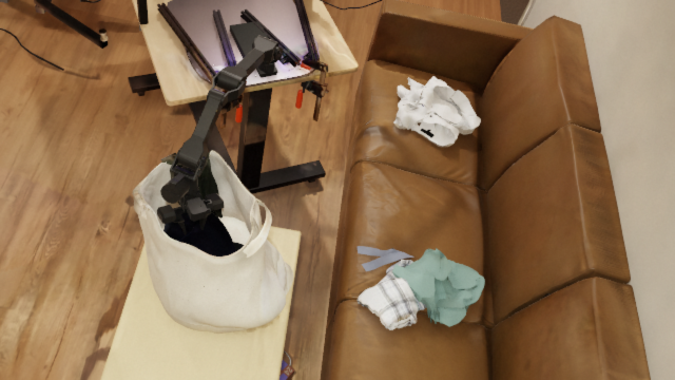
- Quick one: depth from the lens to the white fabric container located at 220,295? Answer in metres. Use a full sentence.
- The camera sees the white fabric container located at 220,295 at a depth of 1.72 meters.
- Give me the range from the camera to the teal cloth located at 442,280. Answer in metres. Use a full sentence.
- Looking through the camera, the teal cloth located at 442,280 is about 2.06 meters away.
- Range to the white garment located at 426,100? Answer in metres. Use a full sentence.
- The range from the camera to the white garment located at 426,100 is 2.53 meters.
